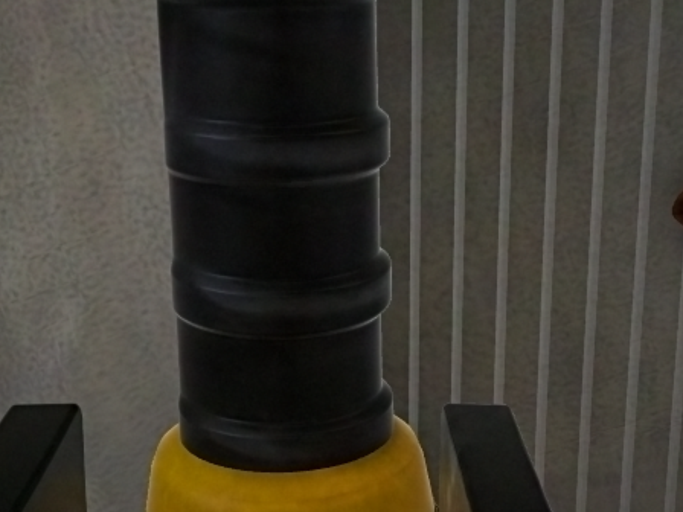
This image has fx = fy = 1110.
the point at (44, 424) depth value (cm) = 10.8
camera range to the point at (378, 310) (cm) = 21.4
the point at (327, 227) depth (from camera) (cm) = 20.4
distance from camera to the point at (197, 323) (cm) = 21.0
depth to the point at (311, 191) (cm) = 20.1
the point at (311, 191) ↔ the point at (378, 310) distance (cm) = 2.9
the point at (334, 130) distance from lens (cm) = 19.9
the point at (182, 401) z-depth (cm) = 22.4
